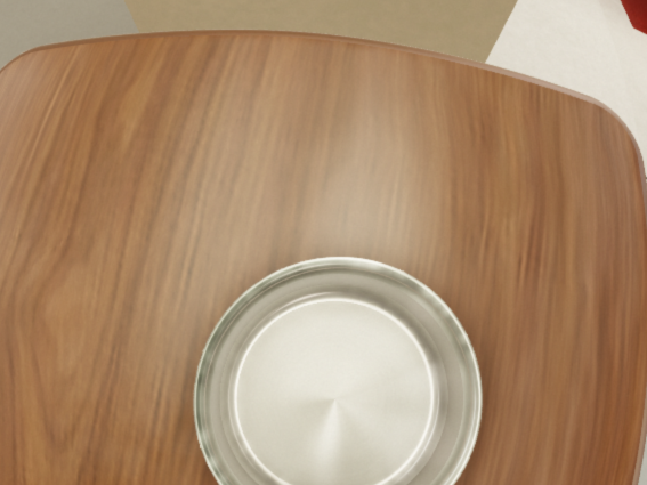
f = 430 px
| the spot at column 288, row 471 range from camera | 0.145 m. |
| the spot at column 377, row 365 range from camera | 0.159 m. |
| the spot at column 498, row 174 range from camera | 0.189 m. |
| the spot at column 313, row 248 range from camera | 0.173 m. |
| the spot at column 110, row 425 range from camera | 0.147 m. |
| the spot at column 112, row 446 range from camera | 0.144 m. |
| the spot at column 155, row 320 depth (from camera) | 0.161 m. |
